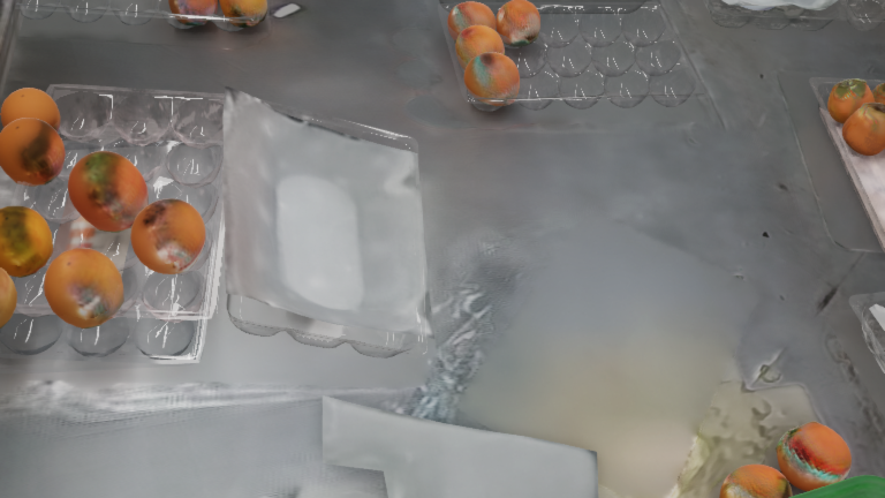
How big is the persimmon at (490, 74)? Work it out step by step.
True size ≈ 4.8 cm
Edge pixels: (464, 74), (518, 74)
Apparent size = 518 − 464 = 54 px
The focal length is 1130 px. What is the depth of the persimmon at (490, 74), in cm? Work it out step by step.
Distance = focal length × true size ÷ apparent size = 1130 × 4.8 ÷ 54 = 100.4 cm
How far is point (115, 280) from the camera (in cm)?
74.1
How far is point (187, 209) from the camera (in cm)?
77.4
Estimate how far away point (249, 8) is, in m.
1.046
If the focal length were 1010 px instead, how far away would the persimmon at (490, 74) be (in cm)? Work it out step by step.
Distance = focal length × true size ÷ apparent size = 1010 × 4.8 ÷ 54 = 89.8 cm
